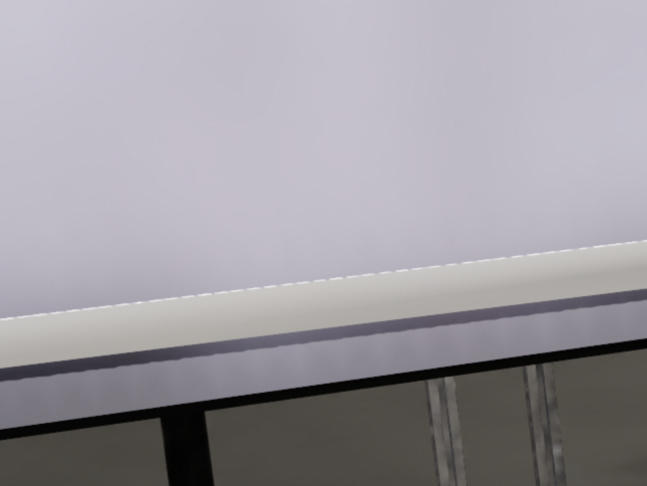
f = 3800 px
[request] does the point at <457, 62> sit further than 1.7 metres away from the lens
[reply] Yes
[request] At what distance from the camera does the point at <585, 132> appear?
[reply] 2.39 metres
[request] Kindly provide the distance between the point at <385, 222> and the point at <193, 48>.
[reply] 0.16 metres
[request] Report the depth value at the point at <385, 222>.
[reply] 2.39 metres
